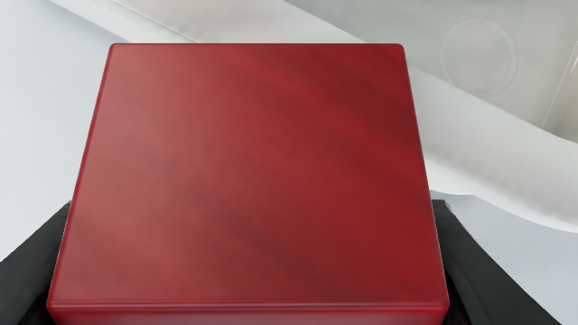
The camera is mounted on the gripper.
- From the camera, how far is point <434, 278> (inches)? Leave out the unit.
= 3.2
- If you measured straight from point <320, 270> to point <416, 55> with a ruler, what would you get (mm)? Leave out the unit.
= 250
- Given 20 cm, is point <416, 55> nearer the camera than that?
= No.
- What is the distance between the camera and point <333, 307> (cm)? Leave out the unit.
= 7.9
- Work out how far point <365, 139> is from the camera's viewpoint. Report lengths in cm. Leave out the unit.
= 9.6
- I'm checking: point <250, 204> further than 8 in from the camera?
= No.
